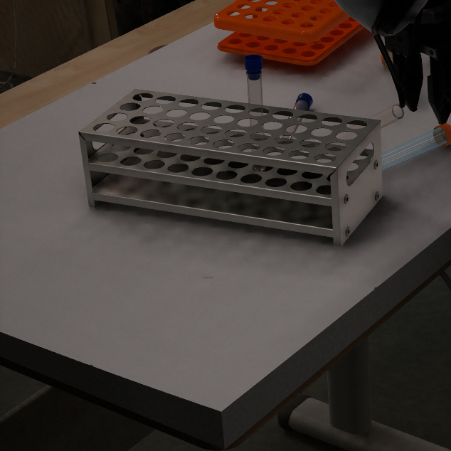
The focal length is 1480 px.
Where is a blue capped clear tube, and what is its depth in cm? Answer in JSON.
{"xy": [254, 94], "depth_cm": 129.7}
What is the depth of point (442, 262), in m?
1.268
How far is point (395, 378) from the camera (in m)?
2.266
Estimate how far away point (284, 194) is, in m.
1.239
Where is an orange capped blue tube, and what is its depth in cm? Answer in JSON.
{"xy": [416, 146], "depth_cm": 137.7}
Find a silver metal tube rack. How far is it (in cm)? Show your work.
Pixel: (195, 178)
Edge pixels: (80, 148), (382, 186)
Apparent size = √((382 - 80)² + (186 - 148)²) = 304 px
Actual size ≈ 26.9 cm
Depth = focal length · actual size / apparent size = 1480 · 26.9 / 304 = 131.0 cm
